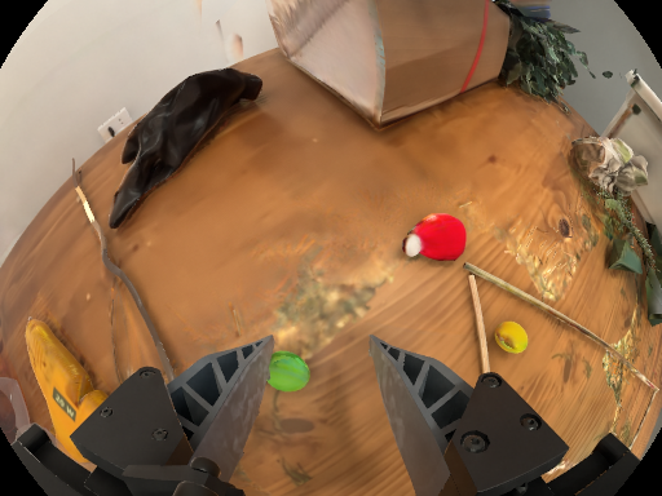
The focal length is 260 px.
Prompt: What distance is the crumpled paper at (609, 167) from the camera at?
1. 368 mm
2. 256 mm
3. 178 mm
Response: 3

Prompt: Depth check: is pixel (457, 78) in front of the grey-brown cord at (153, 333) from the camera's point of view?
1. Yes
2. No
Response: 2

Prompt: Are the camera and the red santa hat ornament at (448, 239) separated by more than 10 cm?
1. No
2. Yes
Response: 2

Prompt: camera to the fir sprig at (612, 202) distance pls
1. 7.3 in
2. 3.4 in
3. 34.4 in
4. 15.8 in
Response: 1

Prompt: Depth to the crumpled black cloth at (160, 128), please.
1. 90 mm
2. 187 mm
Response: 2

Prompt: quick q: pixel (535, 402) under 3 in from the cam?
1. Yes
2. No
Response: 2

